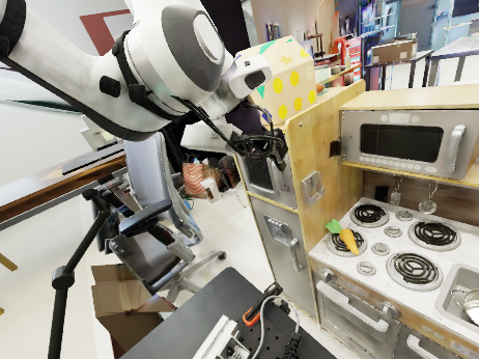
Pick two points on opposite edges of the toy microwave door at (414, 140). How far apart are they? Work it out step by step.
Actual span ≈ 16.1 cm
Endpoints: (414, 110), (414, 172)
Span in the image = 172 − 110 = 62 px
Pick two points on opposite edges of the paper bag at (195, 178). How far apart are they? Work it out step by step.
Actual span ≈ 41.1 cm
Endpoints: (183, 180), (219, 176)
Span in the image = √((219 − 183)² + (180 − 176)²) = 36 px
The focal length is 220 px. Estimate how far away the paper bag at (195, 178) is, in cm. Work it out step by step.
Depth = focal length × actual span / span in the image = 220 × 41.1 / 36 = 251.2 cm
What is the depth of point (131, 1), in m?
0.25
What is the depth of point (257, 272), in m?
1.47
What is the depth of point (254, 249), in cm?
165.0
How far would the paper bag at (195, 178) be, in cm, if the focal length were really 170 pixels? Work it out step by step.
Depth = focal length × actual span / span in the image = 170 × 41.1 / 36 = 194.1 cm
